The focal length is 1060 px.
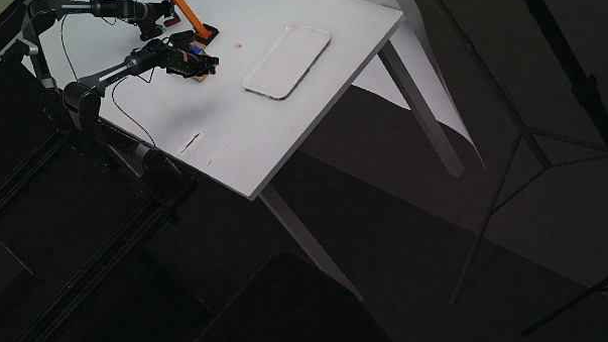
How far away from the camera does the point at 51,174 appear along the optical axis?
335.2 cm

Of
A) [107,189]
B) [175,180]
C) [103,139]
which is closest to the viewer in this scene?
[103,139]

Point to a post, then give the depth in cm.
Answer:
[183,8], 328.5 cm

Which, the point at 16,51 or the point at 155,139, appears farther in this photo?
the point at 155,139

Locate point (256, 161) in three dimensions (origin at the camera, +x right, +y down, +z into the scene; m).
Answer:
(-0.131, -0.025, 2.932)

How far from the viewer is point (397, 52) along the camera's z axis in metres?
3.316

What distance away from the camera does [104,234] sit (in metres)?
3.061

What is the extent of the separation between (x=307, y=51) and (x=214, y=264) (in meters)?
0.855

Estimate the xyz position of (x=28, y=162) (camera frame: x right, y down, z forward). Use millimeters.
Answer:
(-885, -26, 3413)

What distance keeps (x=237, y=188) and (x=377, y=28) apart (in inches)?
24.14

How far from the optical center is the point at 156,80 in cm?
337.5

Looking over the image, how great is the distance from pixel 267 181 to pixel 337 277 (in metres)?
0.556

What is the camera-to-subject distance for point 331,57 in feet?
10.015

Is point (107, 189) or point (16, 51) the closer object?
point (16, 51)

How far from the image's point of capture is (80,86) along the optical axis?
271.4cm

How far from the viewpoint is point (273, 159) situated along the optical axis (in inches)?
114.37

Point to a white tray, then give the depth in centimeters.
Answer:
(277,82), 308.7 centimeters

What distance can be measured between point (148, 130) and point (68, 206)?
334 millimetres

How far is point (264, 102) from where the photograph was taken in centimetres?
306.8
